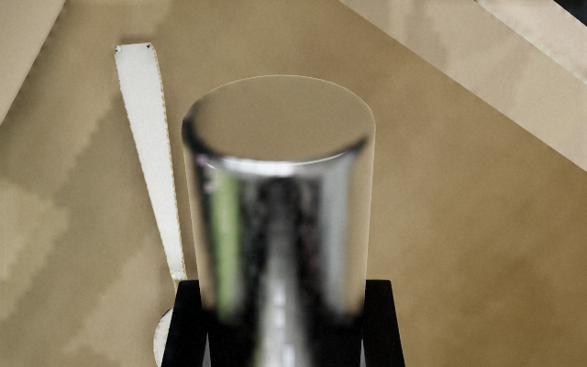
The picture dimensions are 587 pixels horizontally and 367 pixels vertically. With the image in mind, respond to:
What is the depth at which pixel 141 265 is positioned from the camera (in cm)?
26.9

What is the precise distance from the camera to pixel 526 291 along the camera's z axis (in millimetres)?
278

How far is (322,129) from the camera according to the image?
10.3 cm

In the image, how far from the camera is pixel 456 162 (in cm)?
24.3

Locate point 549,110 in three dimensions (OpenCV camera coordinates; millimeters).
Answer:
(44, -13, 119)

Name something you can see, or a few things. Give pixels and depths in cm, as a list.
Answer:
- metallic cylinder [297,270]: 10.6 cm
- spoon [155,139]: 23.0 cm

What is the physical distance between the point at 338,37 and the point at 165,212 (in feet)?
0.28

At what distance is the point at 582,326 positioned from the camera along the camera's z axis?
0.29 meters

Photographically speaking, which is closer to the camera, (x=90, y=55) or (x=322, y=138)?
(x=322, y=138)

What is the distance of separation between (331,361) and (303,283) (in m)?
0.02

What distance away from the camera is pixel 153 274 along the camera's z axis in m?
0.27

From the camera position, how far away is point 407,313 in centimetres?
28.4

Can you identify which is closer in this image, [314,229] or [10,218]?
[314,229]

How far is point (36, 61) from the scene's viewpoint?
221 millimetres

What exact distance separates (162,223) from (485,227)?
0.392 ft

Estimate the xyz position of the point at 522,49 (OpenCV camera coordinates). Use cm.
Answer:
(3.7, -2.2, 11.3)

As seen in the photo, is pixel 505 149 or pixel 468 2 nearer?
pixel 468 2

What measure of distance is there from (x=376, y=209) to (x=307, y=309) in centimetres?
14.6
